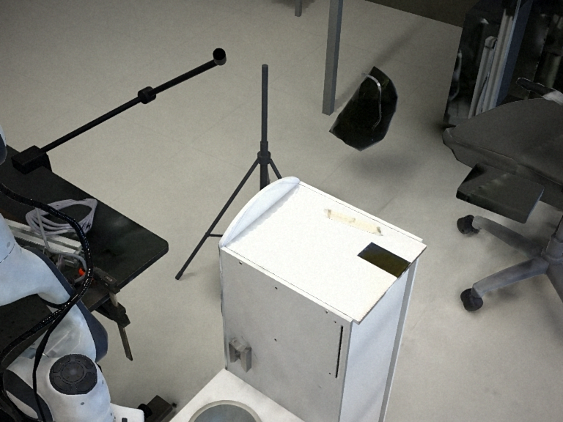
- What is the distance between pixel (336,272) and the grey chair at (513,186), measured point to point? Round it.
- Around 3 ft
- How far is pixel (501,186) beyond pixel (305,220) as seen from the camera? Round it.
- Around 2 ft
- So how far away from us is the grey chair at (513,186) in this picture? Round it.
- Around 6 ft
- Measure the straight-line distance from pixel (501,186) to pixel (305,300). Round it.
- Around 3 ft
- In this picture, how far from the camera is pixel (305,300)? Round it.
- Around 4 ft
- How far apart are pixel (309,310) and pixel (514,168) in real space, point to point? Round it.
- Around 4 ft
- Can you see whether pixel (514,168) or pixel (336,272) is farther from the camera?
- Pixel (514,168)
- From where this photo was taken, how far away is pixel (309,310)? Round it.
- Around 4 ft
